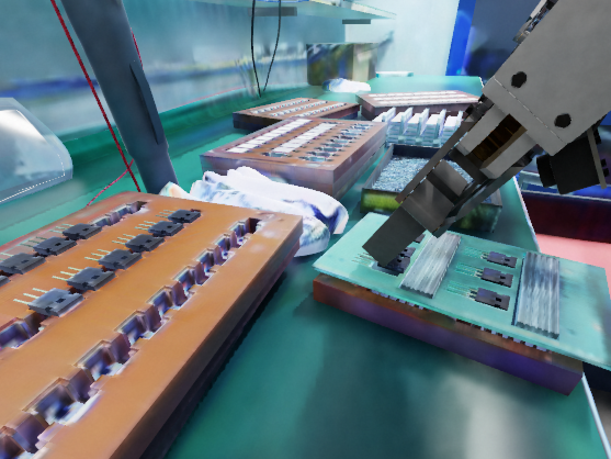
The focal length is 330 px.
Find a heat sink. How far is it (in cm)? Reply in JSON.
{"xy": [533, 279], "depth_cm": 24.1}
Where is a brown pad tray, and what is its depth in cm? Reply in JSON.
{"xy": [313, 166], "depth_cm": 38.7}
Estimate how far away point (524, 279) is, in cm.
24.1
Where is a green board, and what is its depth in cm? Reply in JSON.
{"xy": [585, 317], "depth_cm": 21.2}
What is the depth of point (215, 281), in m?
0.206
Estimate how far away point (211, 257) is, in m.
0.240
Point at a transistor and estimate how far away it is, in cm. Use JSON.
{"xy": [86, 281], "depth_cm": 19.8}
